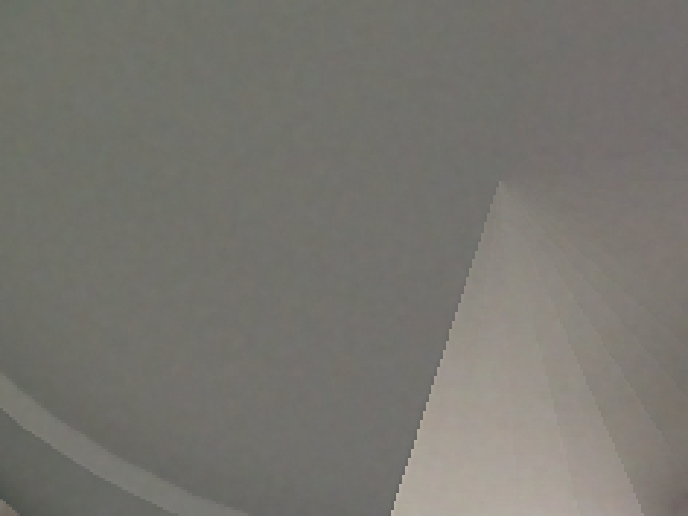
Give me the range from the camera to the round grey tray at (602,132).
Roughly 989 mm.
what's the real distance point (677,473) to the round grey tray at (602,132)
Roughly 62 mm.
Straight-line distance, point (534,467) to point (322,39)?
Roughly 82 mm.
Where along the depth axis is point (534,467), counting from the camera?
Roughly 947 mm.
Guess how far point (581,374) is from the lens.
Roughly 958 mm.
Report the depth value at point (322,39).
Roughly 1000 mm.
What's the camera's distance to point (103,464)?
Roughly 920 mm.
